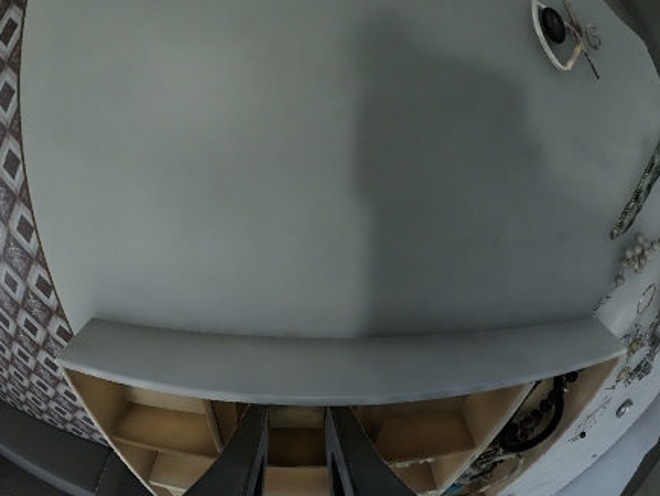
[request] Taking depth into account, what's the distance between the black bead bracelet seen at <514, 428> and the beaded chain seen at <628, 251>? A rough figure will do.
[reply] 0.10m.
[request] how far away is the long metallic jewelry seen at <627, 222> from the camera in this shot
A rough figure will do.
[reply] 0.08m.
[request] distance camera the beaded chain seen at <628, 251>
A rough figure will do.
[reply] 0.08m.
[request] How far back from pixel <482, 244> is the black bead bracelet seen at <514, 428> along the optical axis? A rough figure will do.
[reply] 0.03m.
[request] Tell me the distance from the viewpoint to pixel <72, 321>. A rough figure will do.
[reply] 0.08m.
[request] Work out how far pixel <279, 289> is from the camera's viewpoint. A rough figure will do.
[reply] 0.08m.
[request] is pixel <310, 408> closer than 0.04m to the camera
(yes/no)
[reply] No.
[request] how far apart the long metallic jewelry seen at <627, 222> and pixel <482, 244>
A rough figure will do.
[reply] 0.07m.
